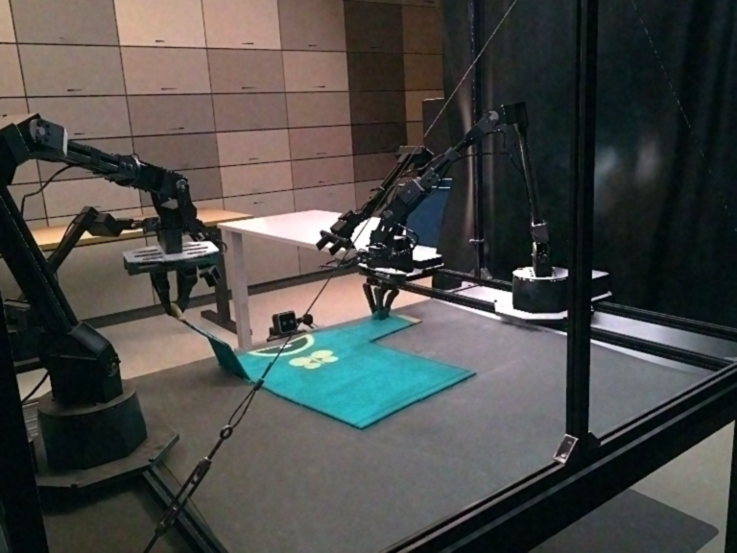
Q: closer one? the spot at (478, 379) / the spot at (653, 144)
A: spot at (478, 379)
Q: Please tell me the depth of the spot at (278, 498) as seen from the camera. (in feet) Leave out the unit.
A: 2.5
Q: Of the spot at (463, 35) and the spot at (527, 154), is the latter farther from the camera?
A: no
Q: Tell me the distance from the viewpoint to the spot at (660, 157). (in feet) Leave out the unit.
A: 4.3
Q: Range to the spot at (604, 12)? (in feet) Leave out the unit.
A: 4.4
